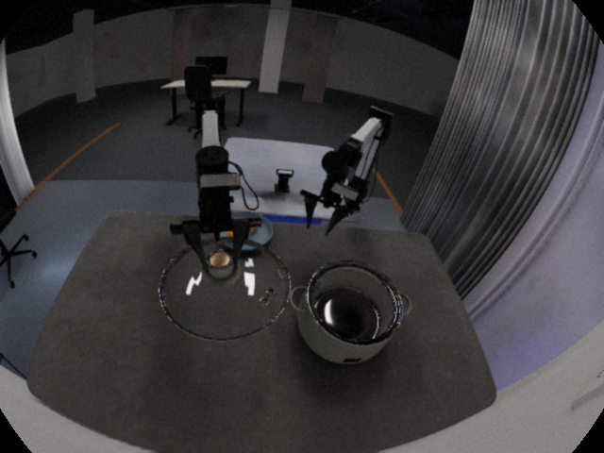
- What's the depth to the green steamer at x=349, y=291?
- Approximately 655 millimetres
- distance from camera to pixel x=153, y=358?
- Approximately 448 millimetres
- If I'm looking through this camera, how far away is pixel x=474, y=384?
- Approximately 482 millimetres
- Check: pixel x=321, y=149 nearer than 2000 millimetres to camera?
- Yes
